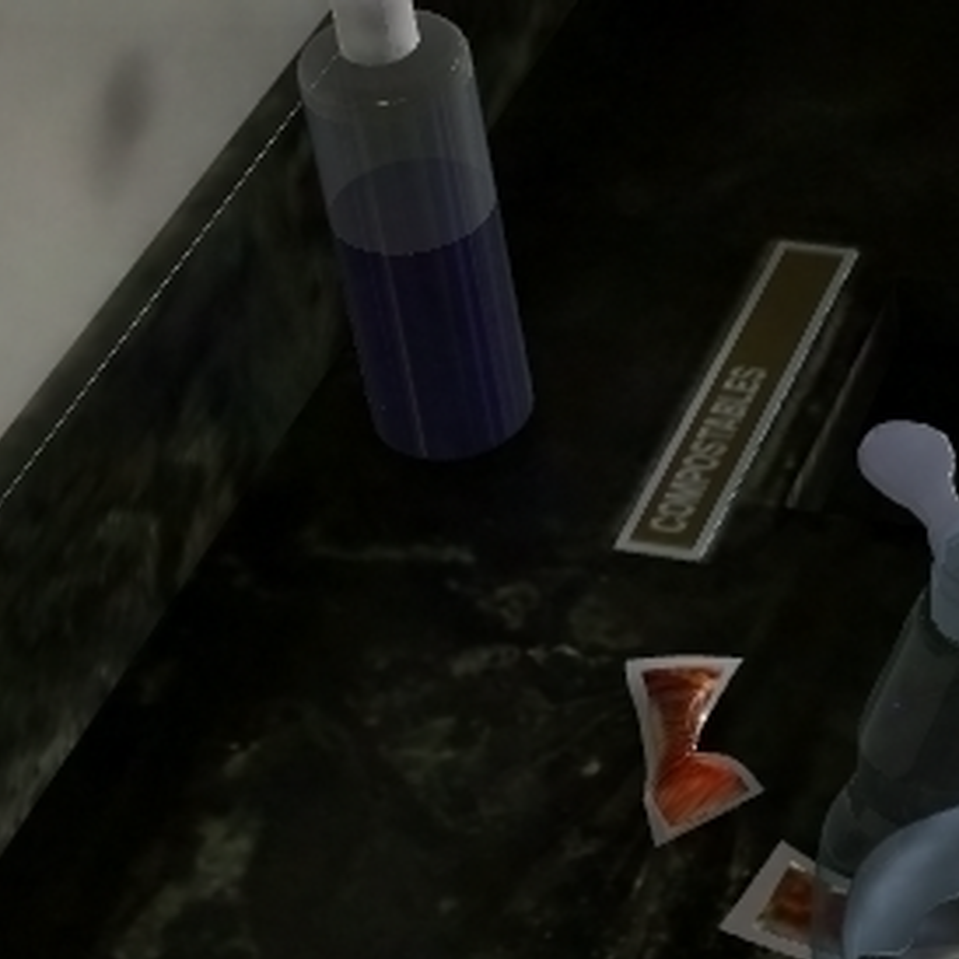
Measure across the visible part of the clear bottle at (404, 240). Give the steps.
Physical size ≈ 5.6 cm
Endpoints: (336, 254), (499, 221)
Size in the image = √((499 - 336)² + (254 - 221)²) = 166 px
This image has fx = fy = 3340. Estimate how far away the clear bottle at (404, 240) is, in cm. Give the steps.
Distance from the camera = focal length · physical size / size in the image = 3340 · 5.6 / 166 = 112.7 cm
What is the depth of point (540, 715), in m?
1.078
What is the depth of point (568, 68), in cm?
136.2
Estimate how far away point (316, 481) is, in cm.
117.5
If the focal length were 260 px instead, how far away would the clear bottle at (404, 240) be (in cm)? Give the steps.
Distance from the camera = focal length · physical size / size in the image = 260 · 5.6 / 166 = 8.8 cm
